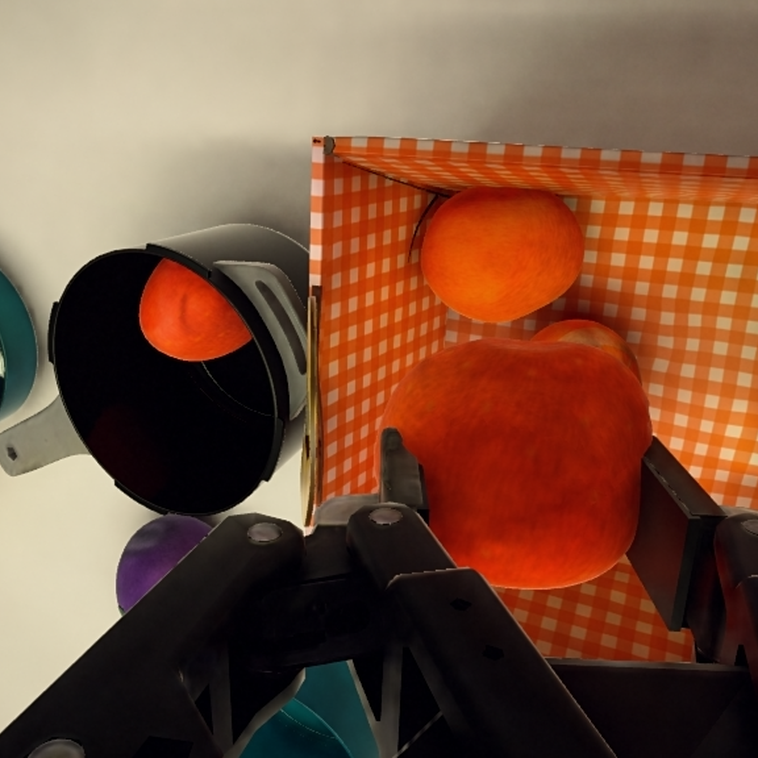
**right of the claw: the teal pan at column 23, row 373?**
no

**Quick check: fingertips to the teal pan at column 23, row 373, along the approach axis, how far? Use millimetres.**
About 258 mm, forward only.

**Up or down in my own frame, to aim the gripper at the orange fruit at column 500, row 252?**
It's up in the gripper's frame.

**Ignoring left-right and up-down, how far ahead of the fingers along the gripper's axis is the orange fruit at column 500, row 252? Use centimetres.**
12.8 cm or so.

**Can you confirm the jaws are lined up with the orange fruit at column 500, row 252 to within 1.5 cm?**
no

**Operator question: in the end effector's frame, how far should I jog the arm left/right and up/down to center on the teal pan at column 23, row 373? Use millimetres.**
You'd move 217 mm left and 66 mm down.

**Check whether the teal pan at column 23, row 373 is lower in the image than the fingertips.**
No.

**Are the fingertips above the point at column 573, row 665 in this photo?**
Yes.

